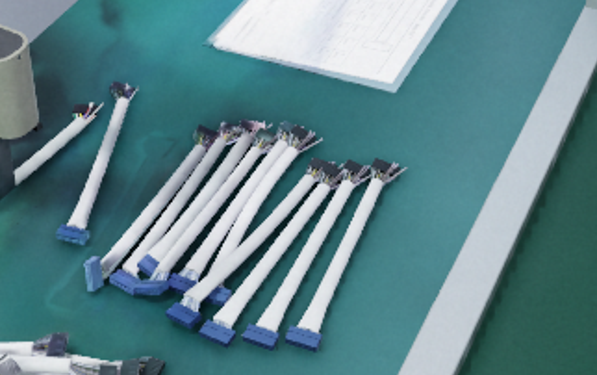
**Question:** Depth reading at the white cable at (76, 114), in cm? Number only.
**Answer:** 115.8

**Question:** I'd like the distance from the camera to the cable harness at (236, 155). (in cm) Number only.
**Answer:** 110.1

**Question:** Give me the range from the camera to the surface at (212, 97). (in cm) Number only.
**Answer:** 119.1

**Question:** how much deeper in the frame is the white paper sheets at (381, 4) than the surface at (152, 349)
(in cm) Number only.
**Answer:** 38.9

